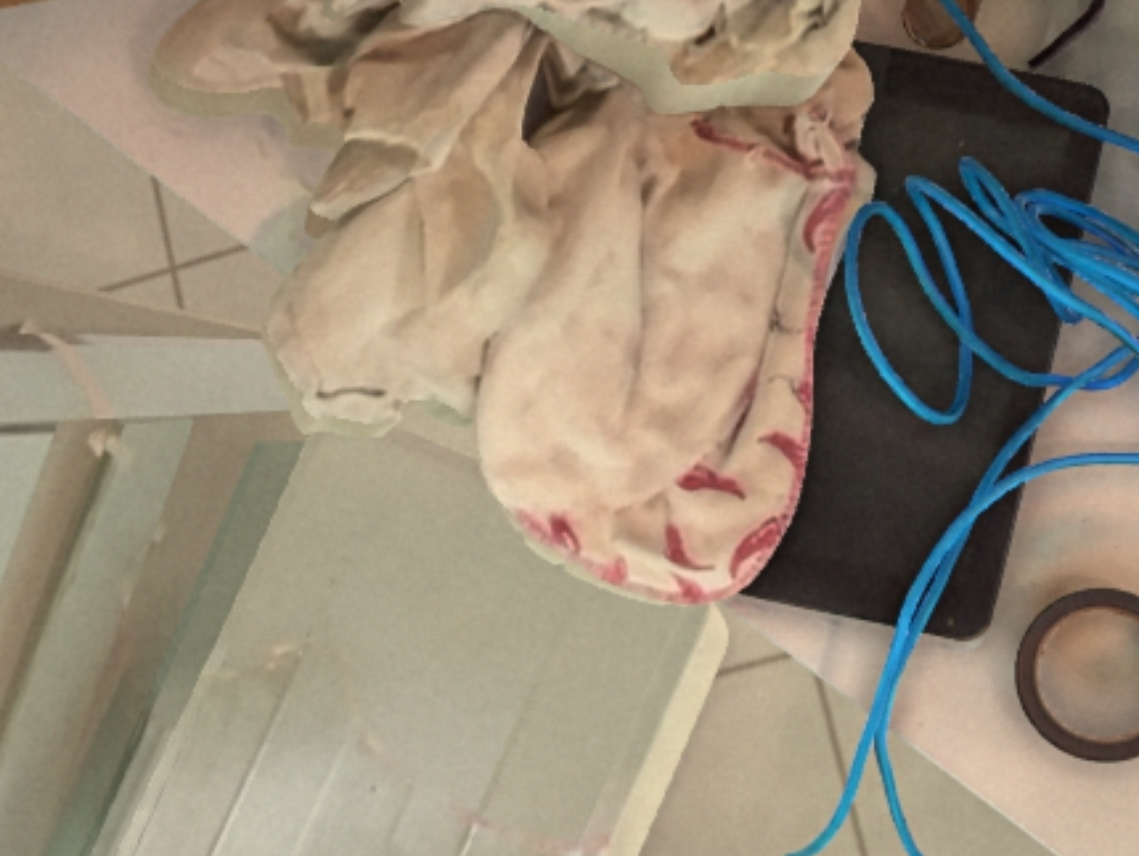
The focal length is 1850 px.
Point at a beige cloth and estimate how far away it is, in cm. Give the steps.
Pixel: (639, 319)
Edge pixels: (154, 93), (839, 260)
Apparent size = sqrt((839 - 154)^2 + (260 - 93)^2) = 705 px
Real size: about 25.1 cm
Depth = focal length * real size / apparent size = 1850 * 25.1 / 705 = 65.9 cm
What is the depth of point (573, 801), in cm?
110.4
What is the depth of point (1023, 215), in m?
0.56
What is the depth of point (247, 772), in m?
1.14
